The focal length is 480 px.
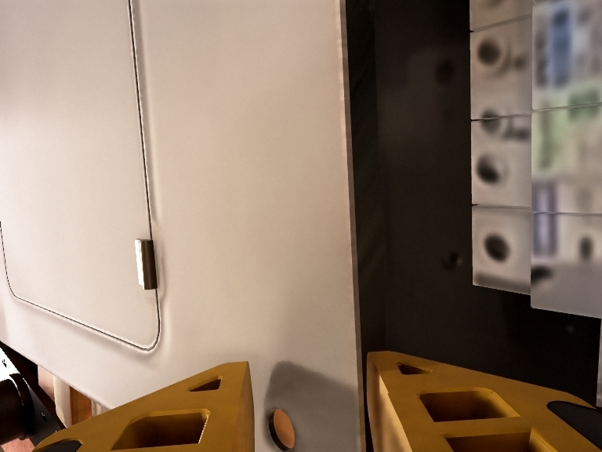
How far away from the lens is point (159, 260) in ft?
0.38

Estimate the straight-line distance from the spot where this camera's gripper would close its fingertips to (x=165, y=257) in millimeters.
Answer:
45

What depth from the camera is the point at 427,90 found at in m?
0.18

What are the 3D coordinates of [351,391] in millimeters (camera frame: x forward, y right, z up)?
(79, 8, -27)

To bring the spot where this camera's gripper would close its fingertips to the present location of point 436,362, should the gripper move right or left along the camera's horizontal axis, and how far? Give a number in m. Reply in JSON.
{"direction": "right", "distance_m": 0.021}

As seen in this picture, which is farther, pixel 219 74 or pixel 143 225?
pixel 143 225

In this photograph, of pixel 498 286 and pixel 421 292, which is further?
pixel 421 292

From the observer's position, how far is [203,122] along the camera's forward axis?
0.10 meters

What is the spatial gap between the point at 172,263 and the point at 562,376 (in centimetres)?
13.4

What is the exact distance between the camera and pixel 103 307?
142 millimetres

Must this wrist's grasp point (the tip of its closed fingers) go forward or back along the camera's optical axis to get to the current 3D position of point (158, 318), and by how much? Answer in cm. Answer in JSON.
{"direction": "forward", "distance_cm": 2.7}

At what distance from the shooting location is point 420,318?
0.641 ft

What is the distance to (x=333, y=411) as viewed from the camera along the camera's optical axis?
3.26 inches

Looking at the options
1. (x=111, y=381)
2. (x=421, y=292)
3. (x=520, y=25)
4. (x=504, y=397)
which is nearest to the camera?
(x=504, y=397)

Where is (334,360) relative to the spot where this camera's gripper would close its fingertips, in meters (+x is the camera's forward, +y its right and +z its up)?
(-0.012, 0.004, 0.006)

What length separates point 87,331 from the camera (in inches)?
5.99

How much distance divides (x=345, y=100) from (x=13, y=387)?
55.0 cm

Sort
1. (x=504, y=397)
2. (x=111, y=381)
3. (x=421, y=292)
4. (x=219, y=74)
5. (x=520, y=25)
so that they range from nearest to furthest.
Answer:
1. (x=504, y=397)
2. (x=219, y=74)
3. (x=520, y=25)
4. (x=111, y=381)
5. (x=421, y=292)

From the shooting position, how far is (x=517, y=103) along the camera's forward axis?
117 millimetres

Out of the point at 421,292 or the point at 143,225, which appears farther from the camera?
the point at 421,292

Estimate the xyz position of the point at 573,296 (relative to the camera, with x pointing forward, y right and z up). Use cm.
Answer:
(10.5, 6.0, -1.5)

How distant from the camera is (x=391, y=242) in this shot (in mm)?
199

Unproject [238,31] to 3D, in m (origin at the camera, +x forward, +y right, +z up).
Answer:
(0.088, -0.011, 0.035)

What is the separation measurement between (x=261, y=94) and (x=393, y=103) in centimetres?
11.5

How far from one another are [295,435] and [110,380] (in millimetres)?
79

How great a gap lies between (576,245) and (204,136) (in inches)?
3.24

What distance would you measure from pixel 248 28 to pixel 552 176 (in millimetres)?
71
